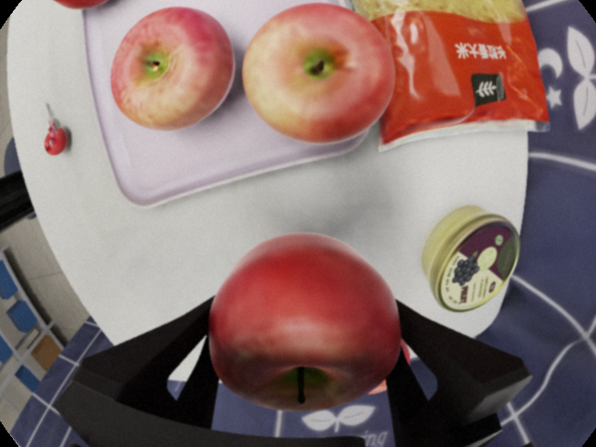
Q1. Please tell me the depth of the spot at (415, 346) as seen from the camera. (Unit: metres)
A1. 0.068

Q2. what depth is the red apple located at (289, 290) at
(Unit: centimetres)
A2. 6.8

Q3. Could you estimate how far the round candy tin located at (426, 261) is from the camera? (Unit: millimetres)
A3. 199

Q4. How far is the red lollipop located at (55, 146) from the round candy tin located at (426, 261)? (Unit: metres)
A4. 0.373

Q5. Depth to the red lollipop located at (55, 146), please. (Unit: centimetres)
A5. 14.9

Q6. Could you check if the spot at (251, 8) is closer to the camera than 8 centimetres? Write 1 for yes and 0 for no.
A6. 0

